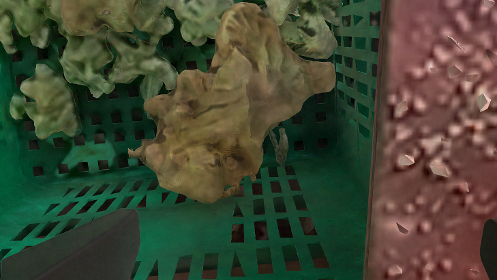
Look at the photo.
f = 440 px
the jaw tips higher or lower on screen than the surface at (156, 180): lower
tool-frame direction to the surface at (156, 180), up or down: down
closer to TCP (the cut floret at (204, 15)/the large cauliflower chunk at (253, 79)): the large cauliflower chunk
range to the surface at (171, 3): 39.8 centimetres
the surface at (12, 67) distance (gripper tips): 41.0 centimetres
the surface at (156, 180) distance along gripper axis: 30.9 centimetres
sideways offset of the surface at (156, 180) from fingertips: 12.8 centimetres to the left
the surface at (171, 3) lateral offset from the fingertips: 10.4 centimetres to the left
